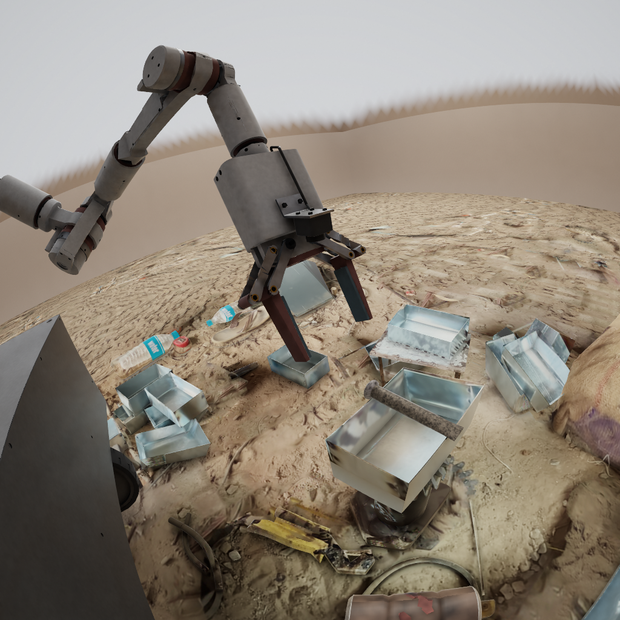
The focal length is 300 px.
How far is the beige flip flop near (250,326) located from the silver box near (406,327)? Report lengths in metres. about 0.615 m
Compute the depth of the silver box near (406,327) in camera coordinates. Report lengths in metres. about 0.676 m
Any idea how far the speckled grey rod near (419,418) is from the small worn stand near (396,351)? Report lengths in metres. about 0.316 m
